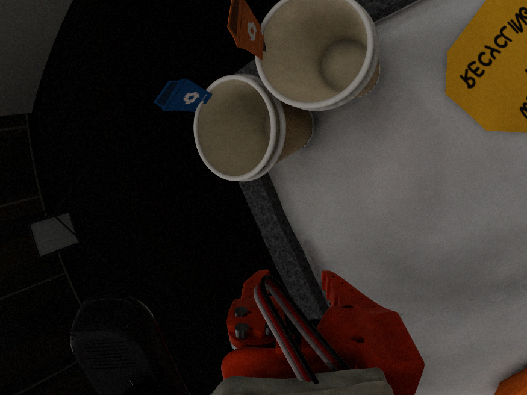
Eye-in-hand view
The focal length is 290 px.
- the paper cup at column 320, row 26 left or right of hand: right
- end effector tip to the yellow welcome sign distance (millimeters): 233
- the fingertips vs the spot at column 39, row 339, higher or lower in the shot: higher
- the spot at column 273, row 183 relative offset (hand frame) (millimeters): left by 27; up by 32; forward by 151
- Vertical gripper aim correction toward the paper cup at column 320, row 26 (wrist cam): up
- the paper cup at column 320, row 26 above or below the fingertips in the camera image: above
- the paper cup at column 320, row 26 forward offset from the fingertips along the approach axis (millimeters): 60
